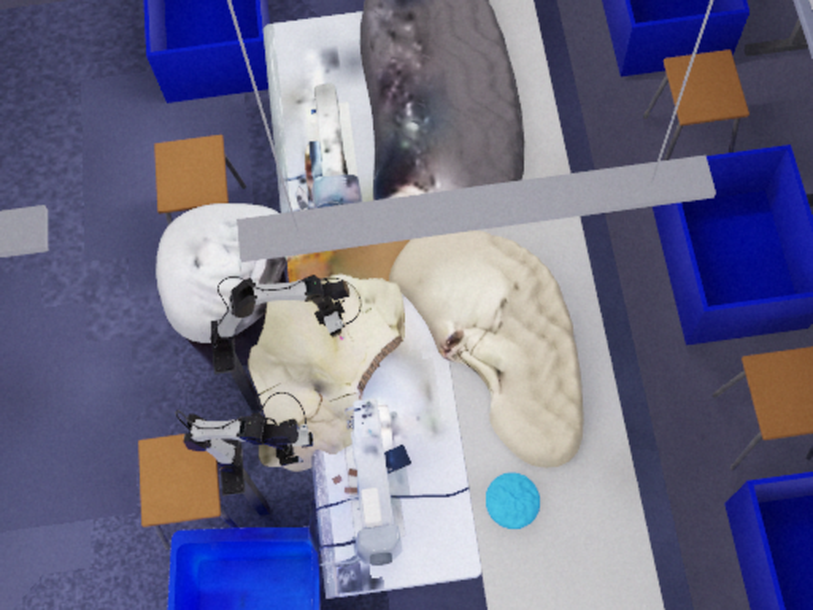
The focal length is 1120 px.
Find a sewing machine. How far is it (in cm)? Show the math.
Location: (372, 426)
Edges: (366, 400), (380, 552)
Span in pixels = √((380 - 366)² + (552 - 400)²) = 153 px
Physical span ≈ 51.6 cm
Depth = focal length · physical span / span in pixels = 1120 · 51.6 / 153 = 377.7 cm
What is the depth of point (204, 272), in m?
4.28
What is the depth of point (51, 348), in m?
5.00
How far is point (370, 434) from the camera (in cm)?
377.9
